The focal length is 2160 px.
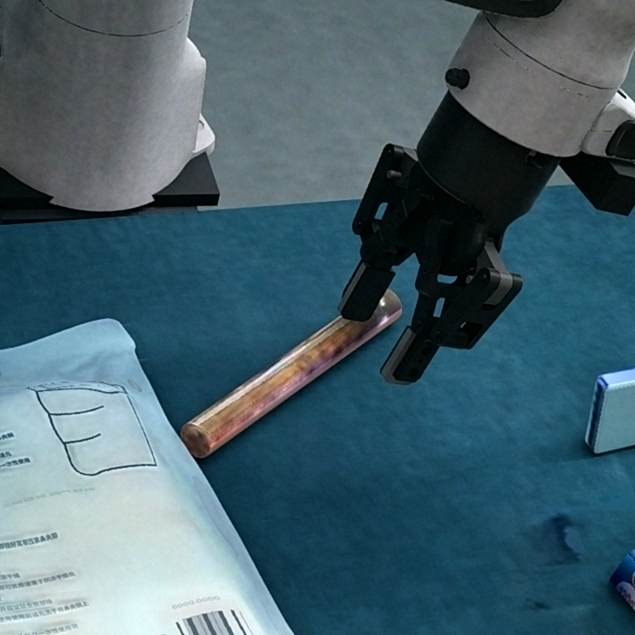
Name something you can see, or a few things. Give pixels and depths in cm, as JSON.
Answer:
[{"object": "brown wooden rod", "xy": [340, 331], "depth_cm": 143.0}]

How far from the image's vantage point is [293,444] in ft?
4.531

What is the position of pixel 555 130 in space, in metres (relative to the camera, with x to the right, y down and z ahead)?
(0.129, -0.102, 1.174)

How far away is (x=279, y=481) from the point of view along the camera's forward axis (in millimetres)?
1356

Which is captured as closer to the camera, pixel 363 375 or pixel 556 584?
pixel 556 584

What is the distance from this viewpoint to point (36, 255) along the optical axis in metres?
1.461

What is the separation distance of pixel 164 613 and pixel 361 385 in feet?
0.927

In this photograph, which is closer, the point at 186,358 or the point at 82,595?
the point at 82,595

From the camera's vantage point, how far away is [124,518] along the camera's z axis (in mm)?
1250

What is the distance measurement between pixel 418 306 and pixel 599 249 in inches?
14.98

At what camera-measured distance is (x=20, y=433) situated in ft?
4.191

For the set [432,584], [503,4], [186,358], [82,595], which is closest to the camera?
[503,4]

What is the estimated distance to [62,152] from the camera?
147.7 cm

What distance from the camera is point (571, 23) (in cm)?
114.5

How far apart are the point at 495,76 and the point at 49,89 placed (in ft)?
1.313

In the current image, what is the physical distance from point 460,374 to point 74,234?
28.2cm

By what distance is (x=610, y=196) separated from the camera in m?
1.223

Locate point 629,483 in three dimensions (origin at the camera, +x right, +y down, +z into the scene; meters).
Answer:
(0.204, 0.109, 1.417)
